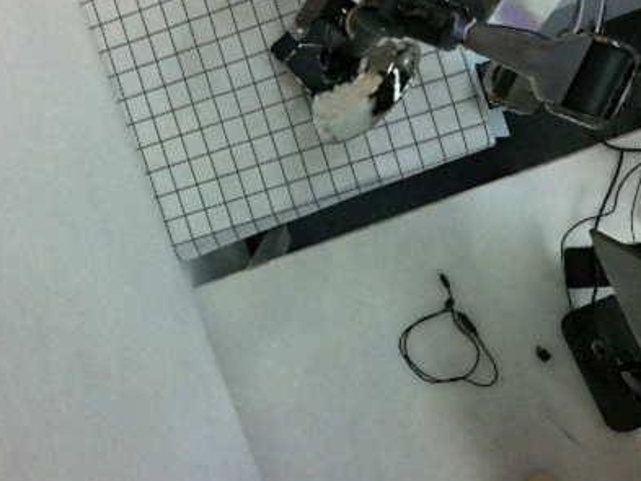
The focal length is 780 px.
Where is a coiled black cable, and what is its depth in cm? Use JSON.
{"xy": [449, 300], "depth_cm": 135.4}
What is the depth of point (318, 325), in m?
1.410
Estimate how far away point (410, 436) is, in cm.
140.3
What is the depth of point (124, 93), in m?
1.420
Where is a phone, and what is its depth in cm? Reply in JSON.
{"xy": [579, 261], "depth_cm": 131.6}
